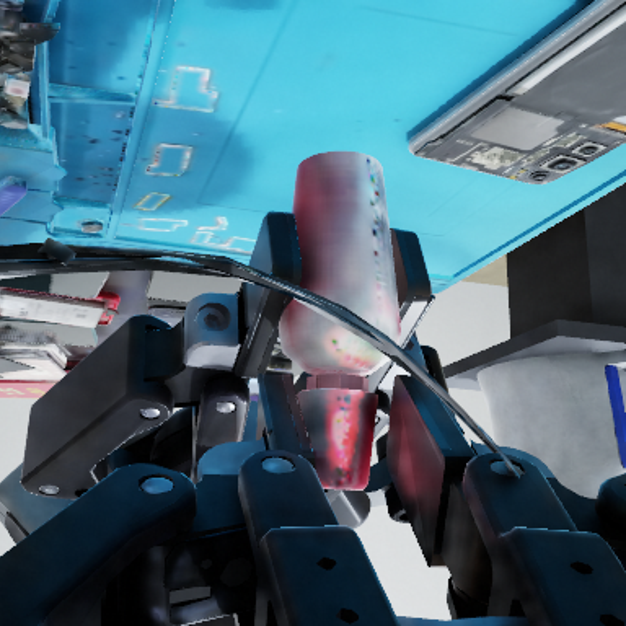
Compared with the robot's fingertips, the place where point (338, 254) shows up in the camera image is higher.
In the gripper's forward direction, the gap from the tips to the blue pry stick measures 227mm.
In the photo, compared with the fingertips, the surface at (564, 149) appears higher.
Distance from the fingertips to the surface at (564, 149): 209mm.
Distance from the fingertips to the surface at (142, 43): 168mm.
